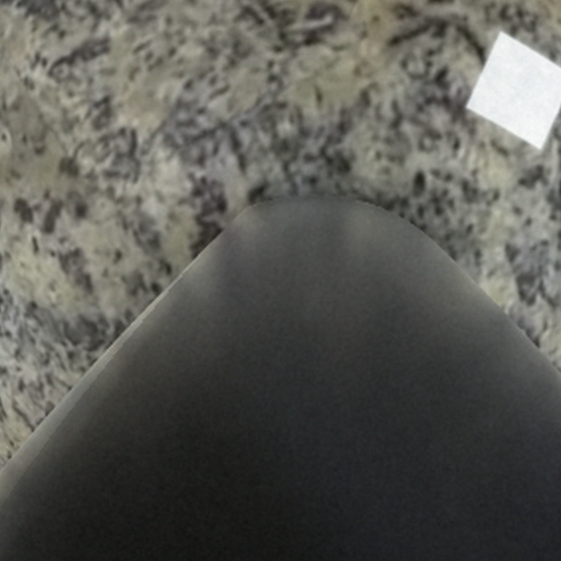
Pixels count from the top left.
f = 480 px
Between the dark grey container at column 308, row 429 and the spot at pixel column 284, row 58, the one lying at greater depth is the spot at pixel column 284, row 58.
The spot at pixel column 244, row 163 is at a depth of 0.160 m.
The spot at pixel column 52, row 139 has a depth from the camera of 0.161 m.
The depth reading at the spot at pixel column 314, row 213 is 0.125 m.
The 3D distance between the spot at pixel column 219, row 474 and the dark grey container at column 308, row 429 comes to 0.008 m.
